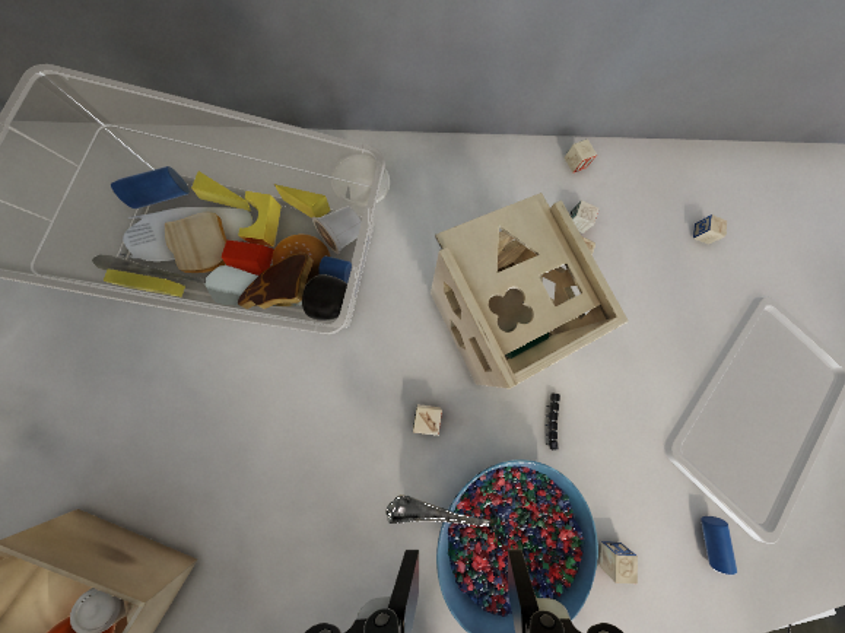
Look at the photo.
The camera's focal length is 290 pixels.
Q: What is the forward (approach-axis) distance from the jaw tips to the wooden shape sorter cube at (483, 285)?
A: 109mm
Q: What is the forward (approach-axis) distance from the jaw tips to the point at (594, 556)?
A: 176mm
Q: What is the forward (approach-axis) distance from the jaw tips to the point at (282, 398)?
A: 195mm
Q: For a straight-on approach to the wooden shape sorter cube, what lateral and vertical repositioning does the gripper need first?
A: right 20mm / up 176mm
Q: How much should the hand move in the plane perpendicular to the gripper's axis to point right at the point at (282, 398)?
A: left 219mm / up 57mm
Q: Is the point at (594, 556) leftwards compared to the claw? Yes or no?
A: no
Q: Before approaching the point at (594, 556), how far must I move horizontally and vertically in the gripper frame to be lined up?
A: right 143mm / down 107mm
